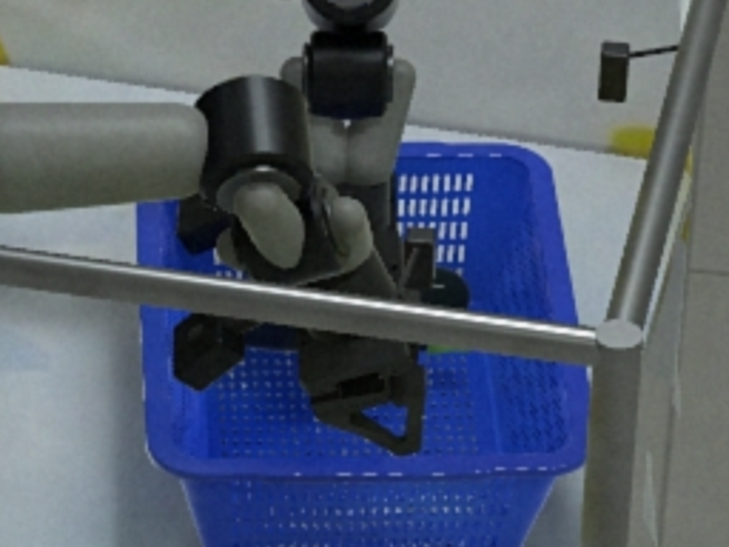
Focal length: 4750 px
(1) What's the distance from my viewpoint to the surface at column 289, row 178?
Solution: Seen from the camera, the surface at column 289, row 178 lies at a depth of 259 cm.
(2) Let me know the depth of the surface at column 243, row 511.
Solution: Relative to the camera, the surface at column 243, row 511 sits at a depth of 296 cm.
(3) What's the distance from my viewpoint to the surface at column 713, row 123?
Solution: In camera coordinates, the surface at column 713, row 123 has a depth of 477 cm.
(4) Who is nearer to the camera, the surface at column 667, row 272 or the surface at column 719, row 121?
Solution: Out of the surface at column 667, row 272 and the surface at column 719, row 121, closest to the camera is the surface at column 667, row 272.
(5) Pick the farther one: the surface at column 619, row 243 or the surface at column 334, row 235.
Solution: In terms of distance to the camera, between the surface at column 619, row 243 and the surface at column 334, row 235 the larger belongs to the surface at column 619, row 243.
